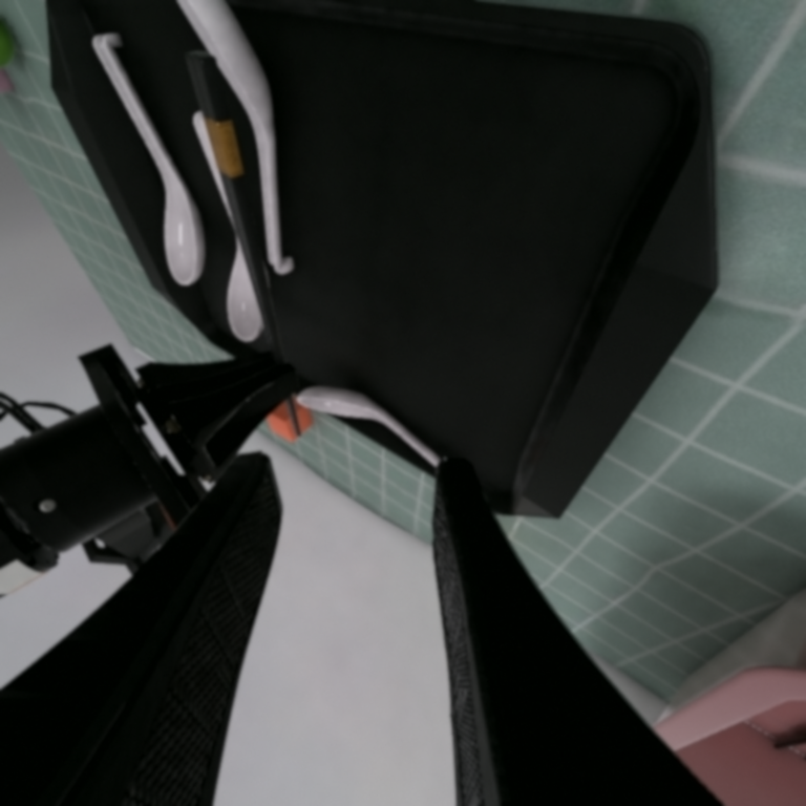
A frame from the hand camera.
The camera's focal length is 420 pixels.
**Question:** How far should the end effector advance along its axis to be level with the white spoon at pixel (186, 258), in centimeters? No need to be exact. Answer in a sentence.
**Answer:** The approach-axis offset between the TCP and the white spoon at pixel (186, 258) is 29 cm.

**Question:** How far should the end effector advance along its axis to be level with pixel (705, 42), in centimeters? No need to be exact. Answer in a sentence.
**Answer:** The approach-axis offset between the TCP and pixel (705, 42) is 8 cm.

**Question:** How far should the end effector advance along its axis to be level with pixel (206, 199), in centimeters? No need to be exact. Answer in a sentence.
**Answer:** The approach-axis offset between the TCP and pixel (206, 199) is 28 cm.

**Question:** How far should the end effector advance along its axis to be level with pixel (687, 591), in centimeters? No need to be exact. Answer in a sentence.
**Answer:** The approach-axis offset between the TCP and pixel (687, 591) is 8 cm.

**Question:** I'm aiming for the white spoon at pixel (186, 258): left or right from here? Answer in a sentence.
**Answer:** To bring the tool in line with the white spoon at pixel (186, 258), nudge it left.

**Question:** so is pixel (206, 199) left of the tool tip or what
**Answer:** yes

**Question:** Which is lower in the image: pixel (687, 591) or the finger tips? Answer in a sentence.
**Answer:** Pixel (687, 591) is lower in the image.

